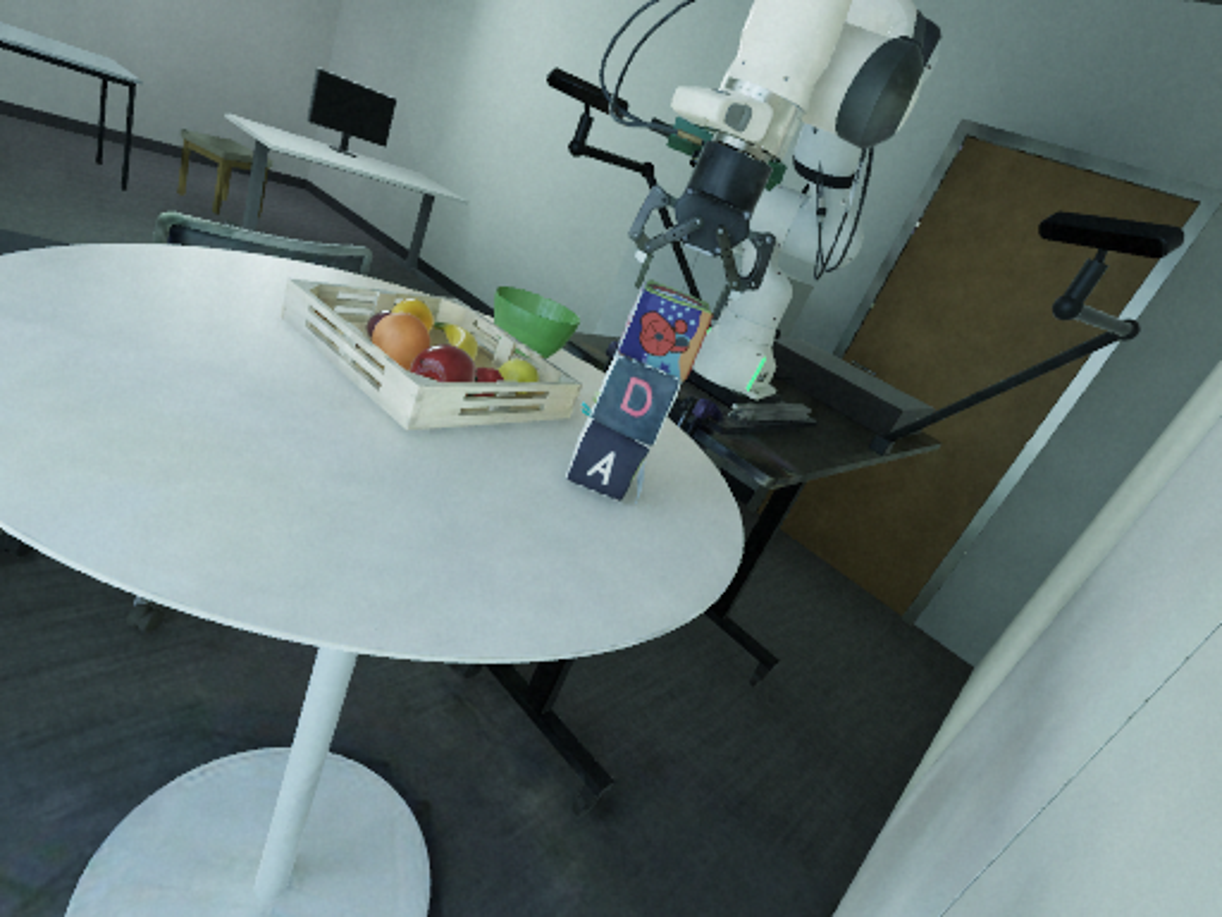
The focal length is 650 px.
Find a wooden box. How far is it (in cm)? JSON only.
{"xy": [418, 411], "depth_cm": 72.4}
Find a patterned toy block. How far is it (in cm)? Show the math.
Pixel: (631, 395)
Endpoints: (615, 430), (646, 363)
Apparent size = √((646 - 615)² + (430 - 363)²) = 74 px
Physical size ≈ 8.4 cm
Depth = focal length × physical size / apparent size = 650 × 8.4 / 74 = 73.8 cm
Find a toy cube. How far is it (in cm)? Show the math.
Pixel: (595, 462)
Endpoints: (575, 447), (644, 475)
Apparent size = √((644 - 575)² + (475 - 447)²) = 74 px
Physical size ≈ 8.6 cm
Depth = focal length × physical size / apparent size = 650 × 8.6 / 74 = 75.5 cm
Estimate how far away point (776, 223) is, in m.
1.224
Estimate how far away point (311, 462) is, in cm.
60.2
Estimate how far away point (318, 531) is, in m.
0.522
